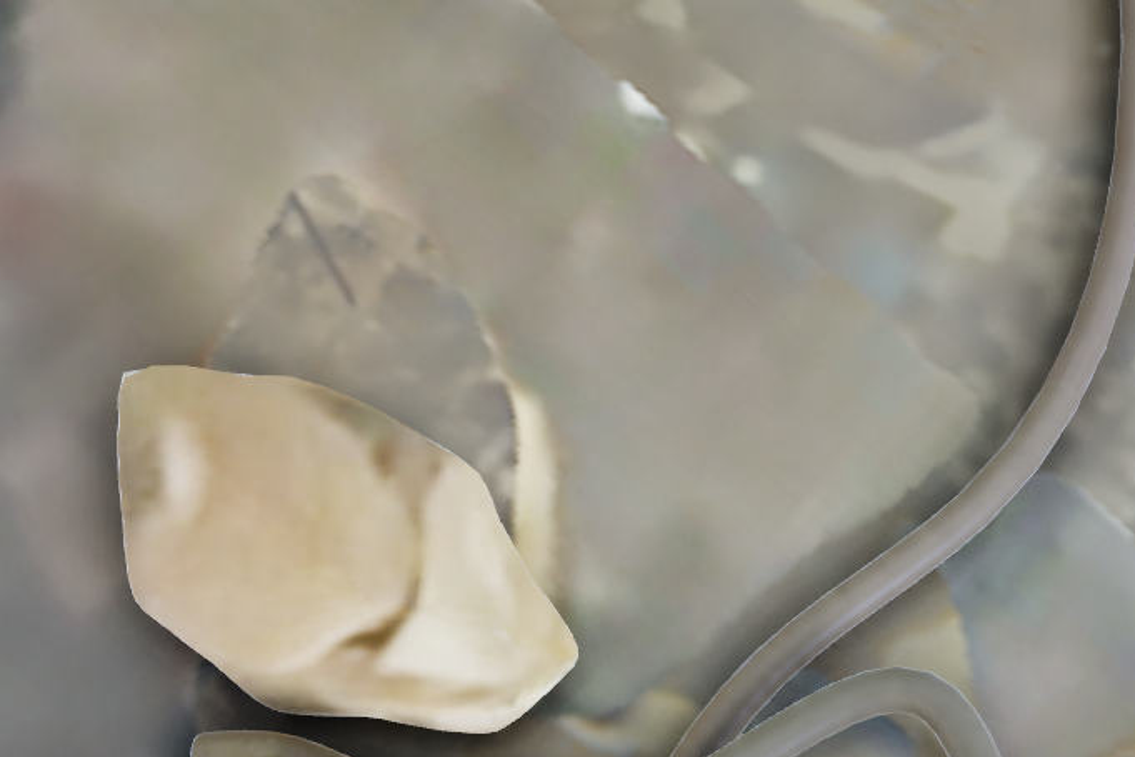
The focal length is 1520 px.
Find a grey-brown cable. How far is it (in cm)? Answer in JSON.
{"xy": [967, 507], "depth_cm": 24.0}
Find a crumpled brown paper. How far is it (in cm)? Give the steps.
Pixel: (247, 519)
Opposite edges: (123, 526), (527, 571)
Span in the image = √((527 − 123)² + (571 − 526)²) = 406 px
True span ≈ 6.1 cm
Distance = focal length × true span ÷ span in the image = 1520 × 6.1 ÷ 406 = 22.8 cm
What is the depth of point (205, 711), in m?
0.23
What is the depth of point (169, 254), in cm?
26.5
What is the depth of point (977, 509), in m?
0.24
